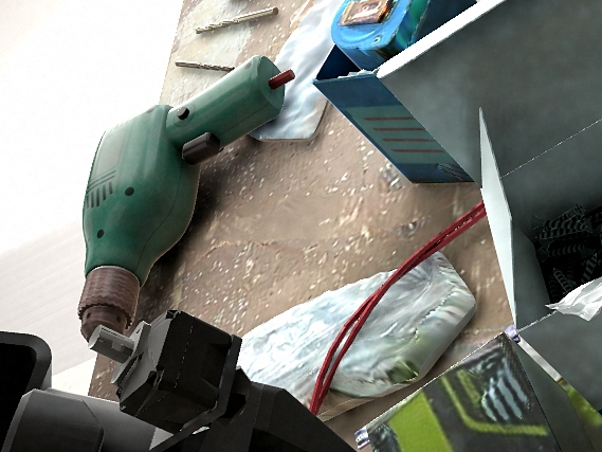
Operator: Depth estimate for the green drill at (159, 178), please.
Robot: around 72.7 centimetres
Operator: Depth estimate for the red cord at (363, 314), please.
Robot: around 55.3 centimetres
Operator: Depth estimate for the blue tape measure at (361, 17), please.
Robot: around 55.5 centimetres
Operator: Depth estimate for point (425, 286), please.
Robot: around 55.9 centimetres
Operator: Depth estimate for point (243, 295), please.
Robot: around 66.8 centimetres
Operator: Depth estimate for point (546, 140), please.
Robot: around 43.8 centimetres
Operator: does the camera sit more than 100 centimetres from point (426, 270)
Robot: no
